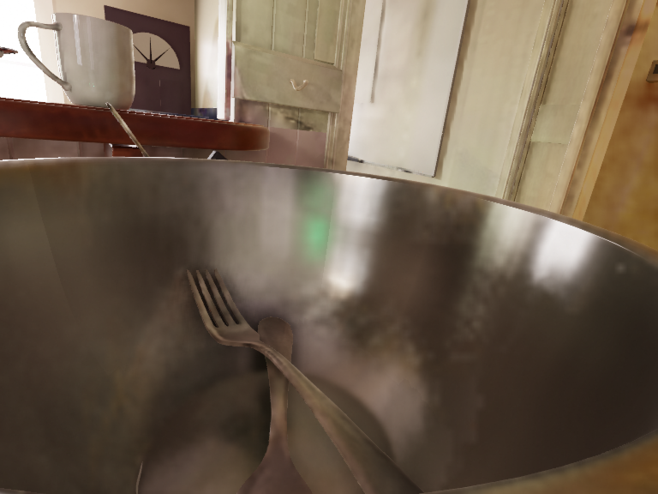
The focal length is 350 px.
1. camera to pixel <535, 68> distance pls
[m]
The camera is 1.257 m from pixel <535, 68>.
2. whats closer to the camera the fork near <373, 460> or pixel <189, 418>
Should be the fork near <373, 460>.
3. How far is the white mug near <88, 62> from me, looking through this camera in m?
Looks like 0.409 m.
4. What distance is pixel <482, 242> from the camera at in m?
0.202 m or so.
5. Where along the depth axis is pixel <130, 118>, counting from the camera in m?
Roughly 0.438 m.
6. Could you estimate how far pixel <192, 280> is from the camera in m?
Close to 0.229 m.
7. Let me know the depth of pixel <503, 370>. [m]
It's 0.172 m away.
